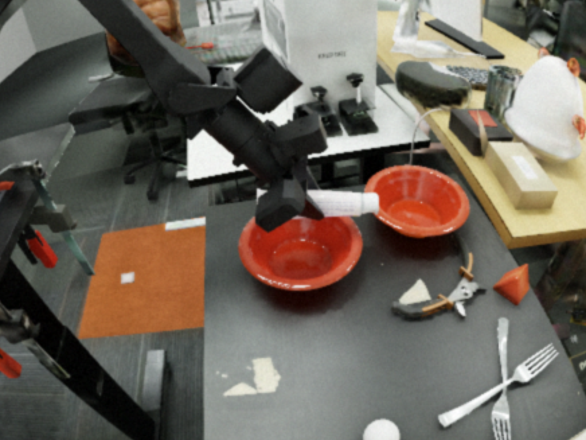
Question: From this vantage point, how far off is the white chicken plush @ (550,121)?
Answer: Its depth is about 64.1 centimeters.

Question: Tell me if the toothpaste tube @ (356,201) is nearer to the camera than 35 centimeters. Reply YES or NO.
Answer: NO

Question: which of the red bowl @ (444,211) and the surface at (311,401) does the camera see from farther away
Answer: The red bowl @ (444,211) is farther.

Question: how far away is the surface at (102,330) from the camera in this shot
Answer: Maybe 133.7 centimeters.

